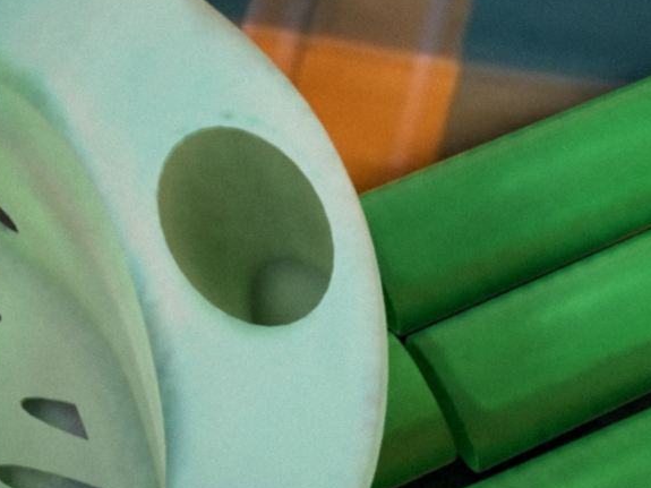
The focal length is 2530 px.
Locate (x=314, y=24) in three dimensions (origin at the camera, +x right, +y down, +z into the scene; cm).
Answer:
(-0.2, -4.8, 55.6)

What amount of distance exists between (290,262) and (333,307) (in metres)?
0.050

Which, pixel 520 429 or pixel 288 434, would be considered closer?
pixel 288 434

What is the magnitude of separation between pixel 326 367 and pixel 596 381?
20.6 centimetres

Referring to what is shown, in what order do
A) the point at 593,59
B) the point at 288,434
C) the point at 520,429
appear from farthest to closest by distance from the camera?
the point at 593,59 > the point at 520,429 > the point at 288,434

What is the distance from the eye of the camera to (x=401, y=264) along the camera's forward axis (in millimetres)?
508

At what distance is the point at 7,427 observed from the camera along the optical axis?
0.367 m

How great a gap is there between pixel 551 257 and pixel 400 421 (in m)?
0.051

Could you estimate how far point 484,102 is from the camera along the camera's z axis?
0.547m

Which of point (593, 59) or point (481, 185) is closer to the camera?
point (481, 185)

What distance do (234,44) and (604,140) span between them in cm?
21.7

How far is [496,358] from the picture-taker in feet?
1.632

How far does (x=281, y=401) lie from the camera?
299 millimetres

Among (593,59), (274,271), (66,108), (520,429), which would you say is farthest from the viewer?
(593,59)

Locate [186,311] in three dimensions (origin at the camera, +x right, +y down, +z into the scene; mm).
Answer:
(-17, 8, 305)

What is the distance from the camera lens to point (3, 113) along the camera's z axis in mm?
335

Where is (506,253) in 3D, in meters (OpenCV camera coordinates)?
(0.037, 0.002, 0.512)

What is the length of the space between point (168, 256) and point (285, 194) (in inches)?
0.95

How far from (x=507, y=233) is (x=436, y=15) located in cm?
6.7

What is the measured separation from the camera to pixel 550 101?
0.547 meters

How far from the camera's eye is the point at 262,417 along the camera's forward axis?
299mm

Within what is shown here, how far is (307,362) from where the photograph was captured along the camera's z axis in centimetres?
30.0

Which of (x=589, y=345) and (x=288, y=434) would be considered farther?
(x=589, y=345)
